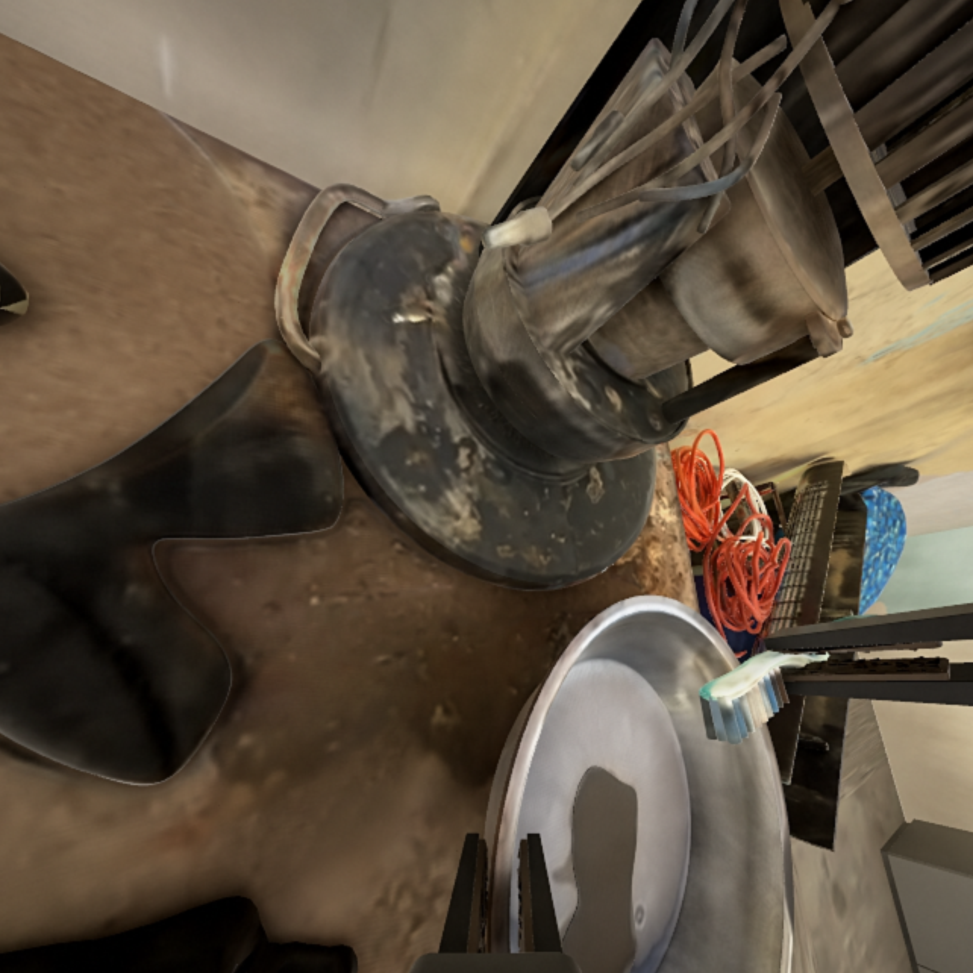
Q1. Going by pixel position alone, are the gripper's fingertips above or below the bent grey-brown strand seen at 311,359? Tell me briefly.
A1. The gripper's fingertips appear below the bent grey-brown strand seen at 311,359 in the 2D image.

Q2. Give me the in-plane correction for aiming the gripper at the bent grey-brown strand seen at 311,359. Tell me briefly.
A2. I'd say 84 millimeters to the left and 184 millimeters up.

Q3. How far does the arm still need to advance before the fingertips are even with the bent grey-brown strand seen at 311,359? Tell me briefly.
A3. Still 42 millimeters.

